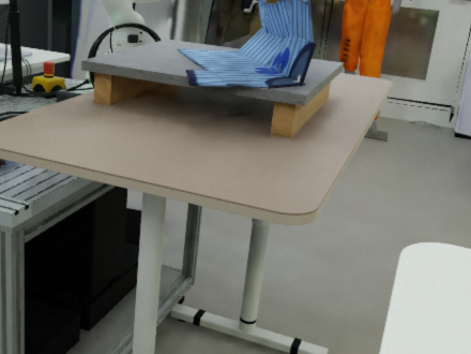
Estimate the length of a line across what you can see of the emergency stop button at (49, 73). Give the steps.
Actual size: about 9.6 cm
Opposite edges: (49, 61), (49, 92)
Size in the image = 92 - 61 = 31 px
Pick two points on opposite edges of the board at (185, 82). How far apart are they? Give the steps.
Actual size: about 55.3 cm
Opposite edges: (81, 69), (326, 101)
Size in the image = sqrt((326 - 81)^2 + (101 - 69)^2) = 247 px
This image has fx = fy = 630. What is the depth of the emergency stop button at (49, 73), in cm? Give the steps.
Distance from the camera = focal length * actual size / size in the image = 630 * 9.6 / 31 = 195.1 cm
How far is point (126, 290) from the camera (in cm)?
206.6
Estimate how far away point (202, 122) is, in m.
1.256
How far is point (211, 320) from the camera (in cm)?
215.7
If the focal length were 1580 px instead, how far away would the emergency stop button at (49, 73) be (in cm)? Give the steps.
Distance from the camera = focal length * actual size / size in the image = 1580 * 9.6 / 31 = 489.3 cm
